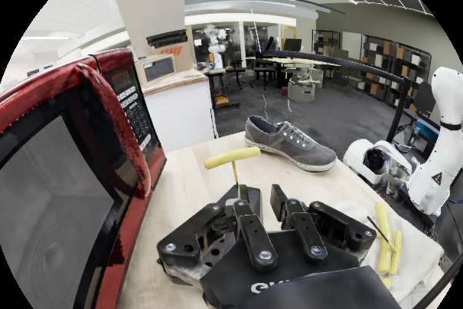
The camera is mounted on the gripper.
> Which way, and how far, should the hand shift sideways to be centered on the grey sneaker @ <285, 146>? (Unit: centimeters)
Right: 9.2 centimeters
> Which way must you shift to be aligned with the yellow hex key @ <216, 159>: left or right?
Left
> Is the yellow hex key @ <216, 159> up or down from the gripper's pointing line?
Up
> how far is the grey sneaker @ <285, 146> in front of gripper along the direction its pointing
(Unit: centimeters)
19.6 centimeters
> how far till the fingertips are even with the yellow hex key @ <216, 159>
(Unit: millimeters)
62 millimeters
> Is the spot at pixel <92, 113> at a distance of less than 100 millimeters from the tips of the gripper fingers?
No
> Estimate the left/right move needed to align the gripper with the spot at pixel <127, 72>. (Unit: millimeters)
Left: 203 millimeters
